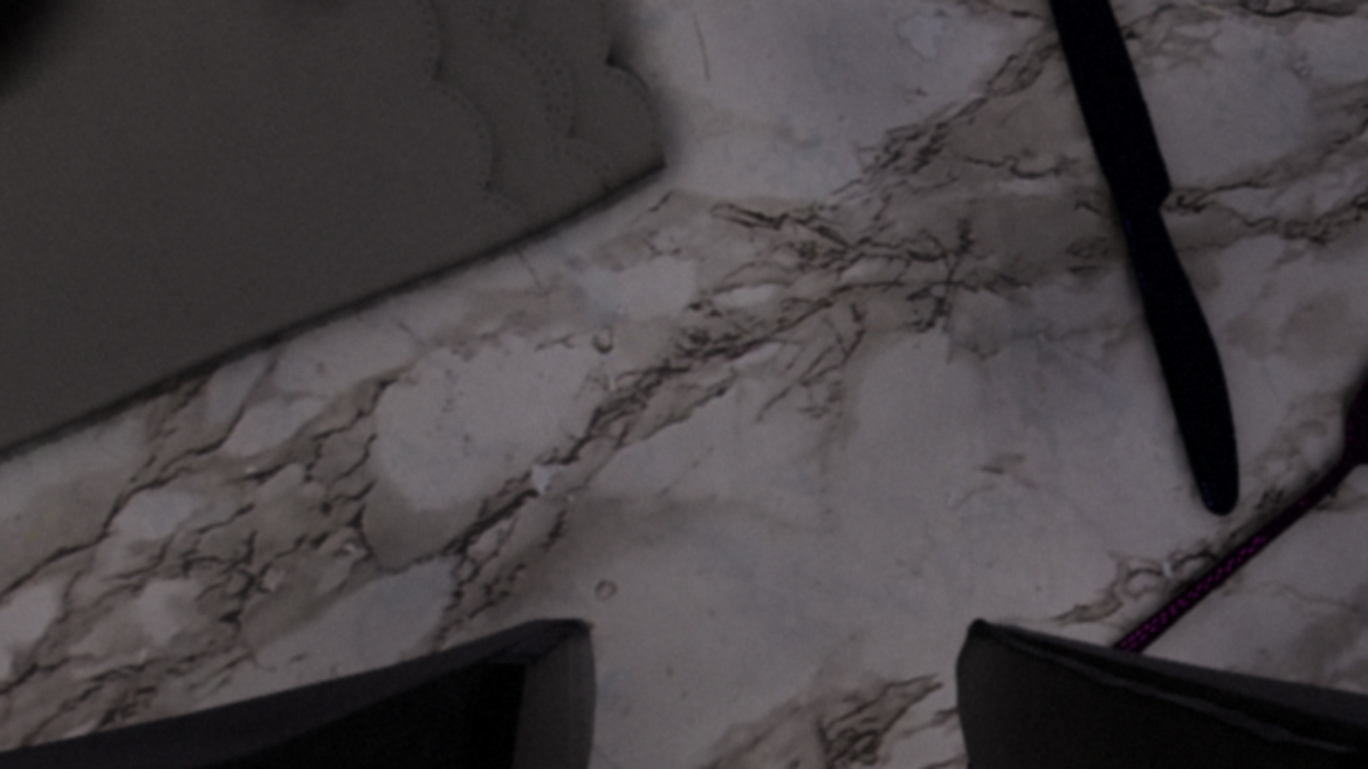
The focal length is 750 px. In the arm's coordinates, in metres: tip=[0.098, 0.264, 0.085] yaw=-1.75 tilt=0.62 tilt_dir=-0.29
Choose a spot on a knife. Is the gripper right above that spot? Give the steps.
Knife: pixel (1193, 382)
Spot straight below the gripper: (715, 511)
Offset right in the picture: about 0.145 m
Offset up in the picture: about 0.039 m
Picture right, in the arm's axes = (cos(yaw), sin(yaw)) = (cos(-1.75), sin(-1.75)) = (-0.178, -0.984)
Picture up, in the arm's axes = (-sin(yaw), cos(yaw)) = (0.984, -0.178)
Move = offset right * picture right + offset up * picture up = 0.145 * (-0.178, -0.984) + 0.039 * (0.984, -0.178) = (0.013, -0.150) m
New position = tip + move = (0.098, 0.264) + (0.013, -0.150) = (0.111, 0.114) m
Distance to move = sqrt(0.013^2 + (-0.150)^2) = 0.151 m
Lined up (within 0.02 m)? 0.151 >= 0.02, so no
